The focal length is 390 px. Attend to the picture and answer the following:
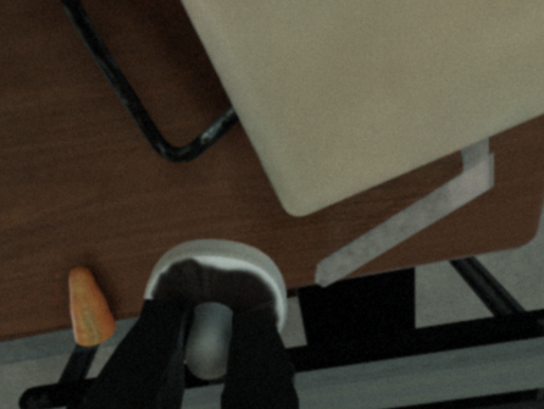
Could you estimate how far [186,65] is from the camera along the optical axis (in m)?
0.226

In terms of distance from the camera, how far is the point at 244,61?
0.131 m

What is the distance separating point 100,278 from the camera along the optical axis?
0.934ft

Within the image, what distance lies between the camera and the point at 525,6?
13.2 centimetres

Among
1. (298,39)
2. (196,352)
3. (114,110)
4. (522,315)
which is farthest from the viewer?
(522,315)

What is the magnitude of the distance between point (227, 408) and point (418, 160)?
11.5 cm

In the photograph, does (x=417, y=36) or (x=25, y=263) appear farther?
(x=25, y=263)

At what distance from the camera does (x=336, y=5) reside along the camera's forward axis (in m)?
0.127

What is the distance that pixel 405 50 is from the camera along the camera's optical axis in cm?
13.5

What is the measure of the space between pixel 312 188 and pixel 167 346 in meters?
0.087

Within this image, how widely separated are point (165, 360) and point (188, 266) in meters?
0.031

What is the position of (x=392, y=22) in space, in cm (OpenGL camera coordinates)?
(3.7, 5.7, -13.1)

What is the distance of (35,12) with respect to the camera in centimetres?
20.8

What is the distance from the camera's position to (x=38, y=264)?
0.275 meters

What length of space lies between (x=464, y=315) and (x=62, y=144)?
1261 mm

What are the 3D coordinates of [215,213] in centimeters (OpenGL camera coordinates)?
(-4.1, -0.7, -26.8)

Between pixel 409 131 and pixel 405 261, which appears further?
pixel 405 261
